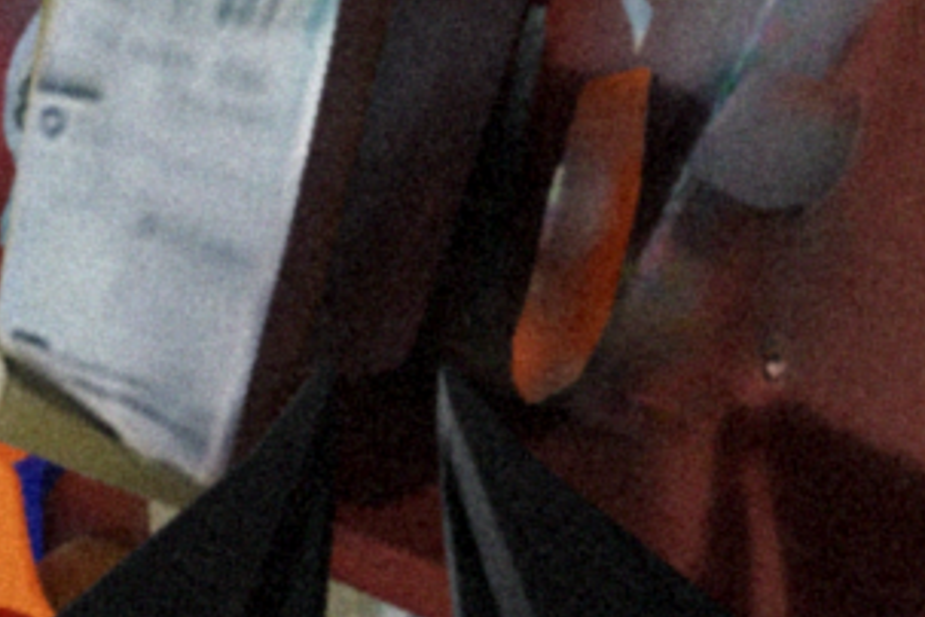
Query: Find the real distance, not the image one, between the small parcel at (132, 187) and the orange utility knife at (584, 184). [centimetres] Round it. Answer in a sentence.
Result: In the real scene, the small parcel at (132, 187) and the orange utility knife at (584, 184) are separated by 16 cm, point to point.
Query: What would a ruler say the orange utility knife at (584, 184) is, lengthwise (centimetres)? Round it. Answer in a sentence.
Result: Physically, the orange utility knife at (584, 184) is about 13 cm in length.
Query: Jaw opening for the orange utility knife at (584, 184) (centimetres)? Round it. Answer in a sentence.
Result: The true width of the orange utility knife at (584, 184) is 3 cm.
Query: Looking at the picture, what's the actual width of the grey rounded blob at (816, 123) (centimetres)? Round it. Answer in a sentence.
Result: A grasp on the grey rounded blob at (816, 123) requires a jaw opening of about 4 cm.
Query: Which is further into the scene, the orange utility knife at (584, 184) or the small parcel at (132, 187)? Answer in a sentence.
Result: Of the orange utility knife at (584, 184) and the small parcel at (132, 187), the more remote from the camera is the orange utility knife.
